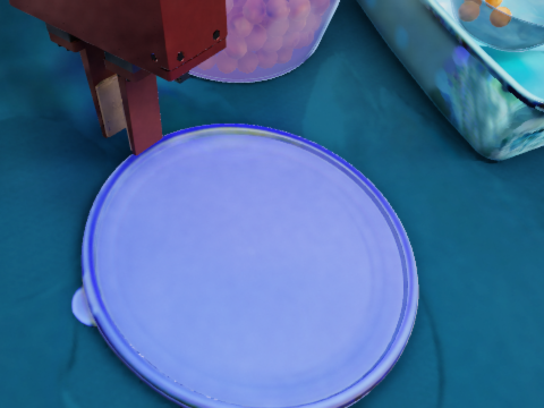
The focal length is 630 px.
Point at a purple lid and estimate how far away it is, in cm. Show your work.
Pixel: (194, 236)
Opposite edges: (81, 265), (415, 265)
Size in the image = 415 - 81 = 334 px
True size: about 20.7 cm
Depth = focal length * true size / size in the image = 630 * 20.7 / 334 = 39.0 cm
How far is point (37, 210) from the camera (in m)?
0.39
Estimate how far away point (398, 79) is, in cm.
50.6
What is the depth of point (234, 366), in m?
0.35
